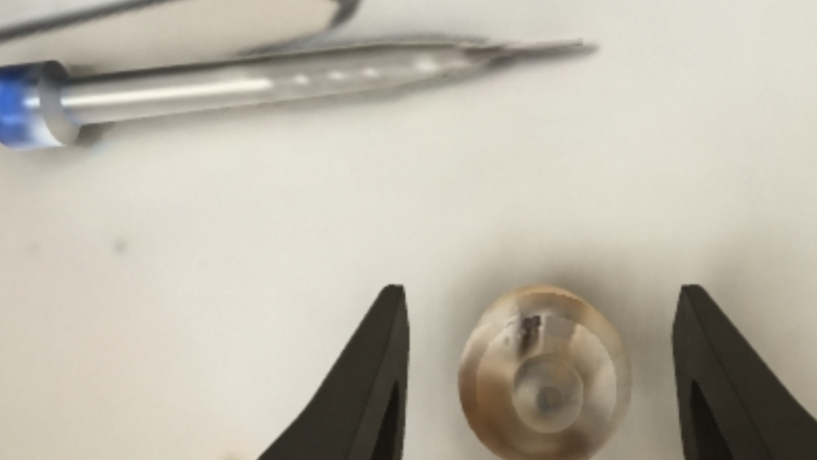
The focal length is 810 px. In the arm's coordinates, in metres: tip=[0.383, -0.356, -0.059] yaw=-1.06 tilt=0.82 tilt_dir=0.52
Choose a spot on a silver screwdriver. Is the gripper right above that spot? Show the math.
Silver screwdriver: pixel (11, 99)
Spot straight below the gripper: (537, 297)
Gap right in the image ≈ -0.102 m
Gap up in the image ≈ 0.040 m
Image right, in the arm's axes = (cos(yaw), sin(yaw)) = (cos(-1.06), sin(-1.06)) = (0.489, -0.872)
Image up, in the arm's axes = (-sin(yaw), cos(yaw)) = (0.872, 0.489)
Move = gap right × image right + gap up × image up = -0.102 × (0.489, -0.872) + 0.040 × (0.872, 0.489) = (-0.015, 0.109) m
Goal = tip + move = (0.383, -0.356) + (-0.015, 0.109) = (0.368, -0.247) m
Distance to move = √((-0.015)² + 0.109²) = 0.110 m
Lined up (within 0.02 m)? 0.110 ≥ 0.02, so no
